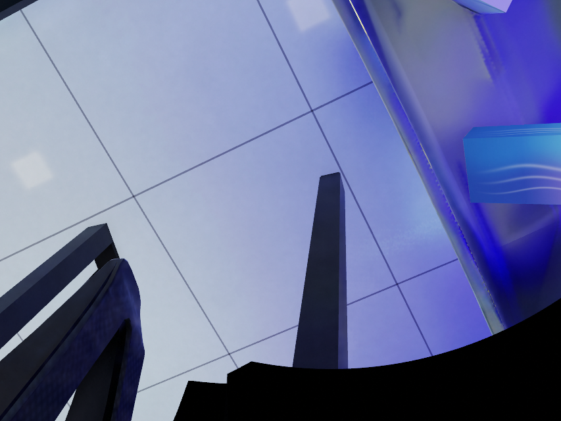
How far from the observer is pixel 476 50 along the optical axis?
1.940ft

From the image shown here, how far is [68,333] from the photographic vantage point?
97 millimetres

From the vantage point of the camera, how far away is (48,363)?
9.0 centimetres

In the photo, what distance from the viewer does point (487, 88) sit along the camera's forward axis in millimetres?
603

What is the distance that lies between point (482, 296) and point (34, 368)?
463 millimetres

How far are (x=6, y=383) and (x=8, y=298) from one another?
0.905 metres

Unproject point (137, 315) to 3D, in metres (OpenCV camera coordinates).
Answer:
(-0.030, 0.022, 0.124)

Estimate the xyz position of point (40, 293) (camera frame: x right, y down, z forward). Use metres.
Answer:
(-0.383, 0.132, 0.947)

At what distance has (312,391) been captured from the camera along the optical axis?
0.058ft

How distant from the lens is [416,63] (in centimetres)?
60.3

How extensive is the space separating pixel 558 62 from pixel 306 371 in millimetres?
665

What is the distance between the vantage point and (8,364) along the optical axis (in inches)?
3.55

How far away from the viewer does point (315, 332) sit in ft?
1.808

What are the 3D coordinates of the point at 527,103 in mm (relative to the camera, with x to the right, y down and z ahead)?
(277, -120, 603)

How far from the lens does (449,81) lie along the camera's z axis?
1.984ft

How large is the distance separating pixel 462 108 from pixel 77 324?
0.581 m

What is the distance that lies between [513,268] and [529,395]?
0.653 meters
